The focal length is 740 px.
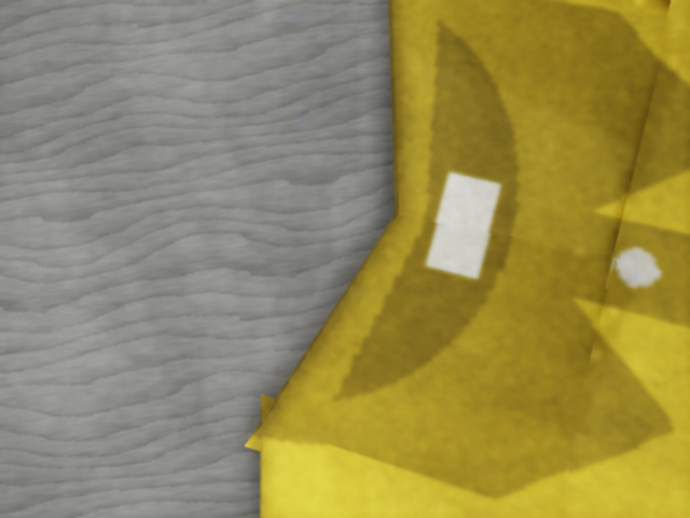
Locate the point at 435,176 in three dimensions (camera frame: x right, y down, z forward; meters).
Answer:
(0.022, -0.020, 0.178)

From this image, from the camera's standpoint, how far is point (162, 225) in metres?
0.188

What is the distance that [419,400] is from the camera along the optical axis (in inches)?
6.69

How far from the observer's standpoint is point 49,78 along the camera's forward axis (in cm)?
19.5

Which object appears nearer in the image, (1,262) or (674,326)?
(674,326)

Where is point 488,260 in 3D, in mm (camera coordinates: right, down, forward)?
(34, 0, 173)

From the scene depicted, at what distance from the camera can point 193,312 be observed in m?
0.184

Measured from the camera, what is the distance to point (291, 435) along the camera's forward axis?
0.174 meters

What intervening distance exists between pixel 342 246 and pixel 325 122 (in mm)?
32

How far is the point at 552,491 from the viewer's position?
0.531 feet

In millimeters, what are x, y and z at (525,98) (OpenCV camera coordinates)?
(43, -38, 176)

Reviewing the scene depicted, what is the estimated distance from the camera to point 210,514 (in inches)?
7.02

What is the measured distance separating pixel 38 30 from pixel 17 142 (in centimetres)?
3.1

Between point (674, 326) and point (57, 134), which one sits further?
point (57, 134)

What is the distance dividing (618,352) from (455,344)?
1.40 inches

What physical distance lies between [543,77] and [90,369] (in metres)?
0.132

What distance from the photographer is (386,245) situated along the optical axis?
178 mm

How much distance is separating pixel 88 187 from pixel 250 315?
0.177 feet

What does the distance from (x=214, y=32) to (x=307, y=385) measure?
0.309 feet

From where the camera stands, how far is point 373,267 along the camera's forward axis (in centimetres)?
17.7
